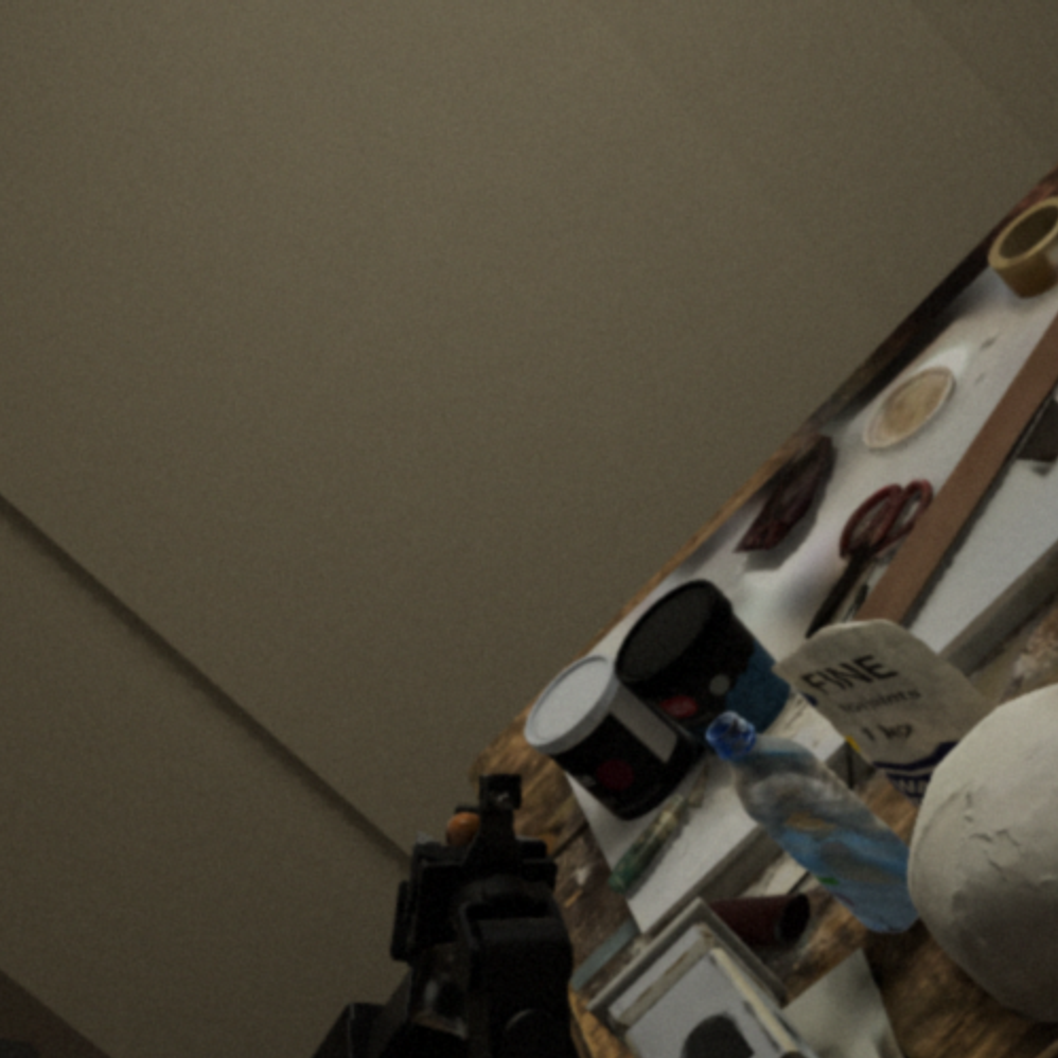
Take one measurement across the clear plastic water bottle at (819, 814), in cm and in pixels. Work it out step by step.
True span ≈ 6.6 cm
Edges: (785, 849), (847, 787)
Span in the image = √((847 − 785)² + (849 − 787)²) = 88 px
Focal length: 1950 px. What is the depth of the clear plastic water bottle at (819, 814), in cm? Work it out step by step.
Distance from the camera = focal length × true span / span in the image = 1950 × 6.6 / 88 = 146.2 cm
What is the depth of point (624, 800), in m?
1.834
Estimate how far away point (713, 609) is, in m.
1.751
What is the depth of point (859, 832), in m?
1.464
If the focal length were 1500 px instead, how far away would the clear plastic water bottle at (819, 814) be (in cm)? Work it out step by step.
Distance from the camera = focal length × true span / span in the image = 1500 × 6.6 / 88 = 112.5 cm
